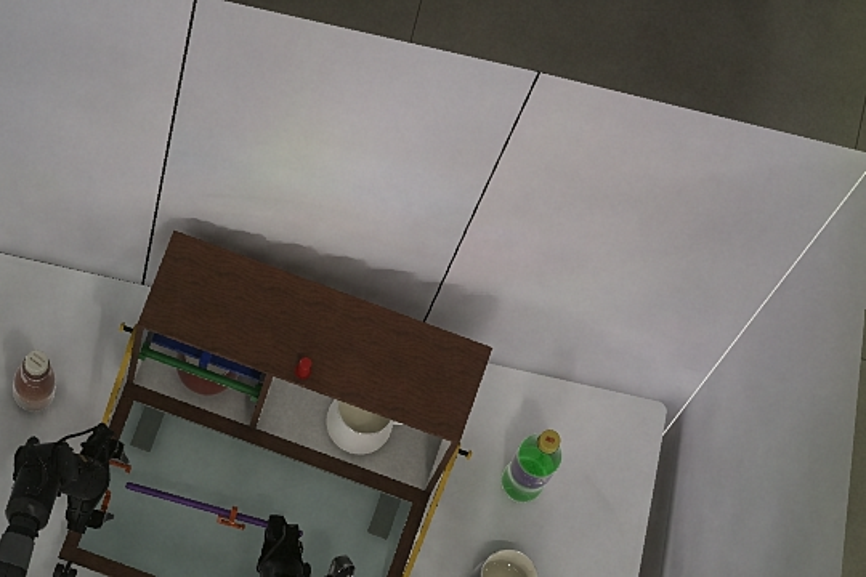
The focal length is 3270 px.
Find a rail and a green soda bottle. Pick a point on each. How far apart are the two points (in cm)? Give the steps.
Rail: pixel (185, 500), depth ≈ 448.9 cm
Green soda bottle: pixel (539, 454), depth ≈ 451.4 cm
Gap across the image ≈ 49.2 cm
Depth gap = 451.4 - 448.9 = 2.5 cm
Straight-line distance = √(gap across the image² + depth gap²) = √(49.2² + 2.5²) = 49.3 cm
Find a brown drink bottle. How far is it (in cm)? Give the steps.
Location: (40, 374)
Edges: (14, 380), (56, 380)
Span in pixels = 56 - 14 = 42 px
Actual span ≈ 5.8 cm
Distance = focal length · actual span / span in pixels = 3270 · 5.8 / 42 = 451.6 cm
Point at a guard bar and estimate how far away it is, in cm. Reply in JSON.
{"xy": [165, 358], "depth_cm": 450.3}
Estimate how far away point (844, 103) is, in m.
5.735
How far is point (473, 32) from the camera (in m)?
5.693
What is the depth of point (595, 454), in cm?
474.4
